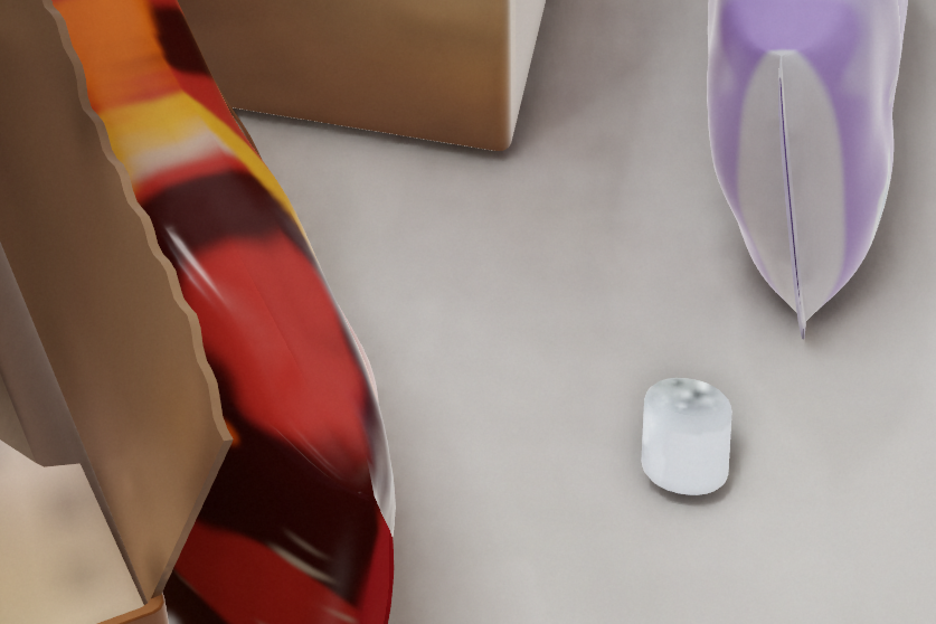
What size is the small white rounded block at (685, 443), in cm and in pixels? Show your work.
Real size ≈ 2.7 cm
Endpoints: (683, 494), (689, 379)
Size in the image = √((689 − 683)² + (494 − 379)²) = 115 px
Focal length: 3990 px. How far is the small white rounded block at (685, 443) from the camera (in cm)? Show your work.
Depth = focal length × real size ÷ size in the image = 3990 × 2.7 ÷ 115 = 93.7 cm
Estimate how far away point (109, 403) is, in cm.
78.3
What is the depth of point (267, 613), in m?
0.859
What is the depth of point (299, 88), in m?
0.989
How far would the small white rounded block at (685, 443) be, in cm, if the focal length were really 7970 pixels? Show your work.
Depth = focal length × real size ÷ size in the image = 7970 × 2.7 ÷ 115 = 187.1 cm
